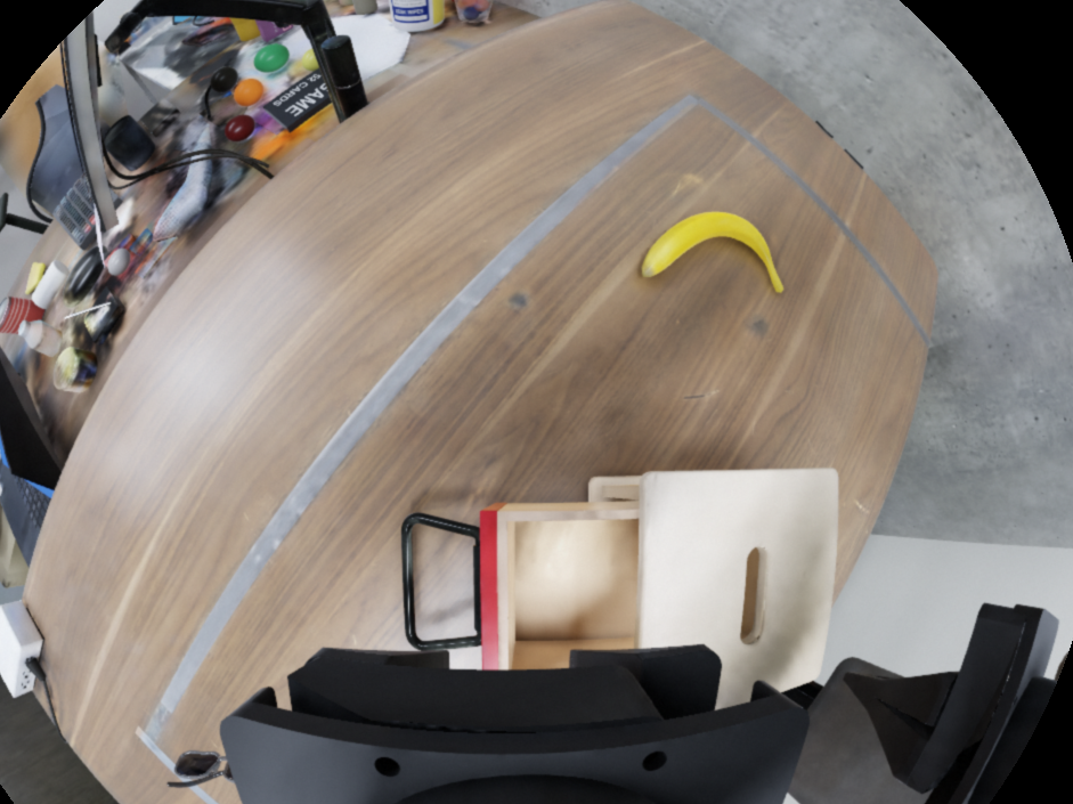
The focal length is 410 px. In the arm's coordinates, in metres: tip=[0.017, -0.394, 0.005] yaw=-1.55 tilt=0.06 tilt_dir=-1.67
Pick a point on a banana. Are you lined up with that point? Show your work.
Banana: pixel (692, 234)
Where the gripper would land: (500, 614)
Offset right in the image ~ 0.177 m
Offset up in the image ~ 0.290 m
Image right, in the arm's axes = (cos(yaw), sin(yaw)) = (cos(-1.55), sin(-1.55)) = (0.021, -1.000)
Image up, in the arm's axes = (-sin(yaw), cos(yaw)) = (1.000, 0.021)
Move = offset right * image right + offset up * image up = 0.177 * (0.021, -1.000) + 0.290 * (1.000, 0.021) = (0.294, -0.171) m
New position = tip + move = (0.017, -0.394) + (0.294, -0.171) = (0.311, -0.565) m
Distance to move = sqrt(0.294**2 + (-0.171)**2) = 0.340 m
Lined up (within 0.02 m)? 0.340 >= 0.02, so no
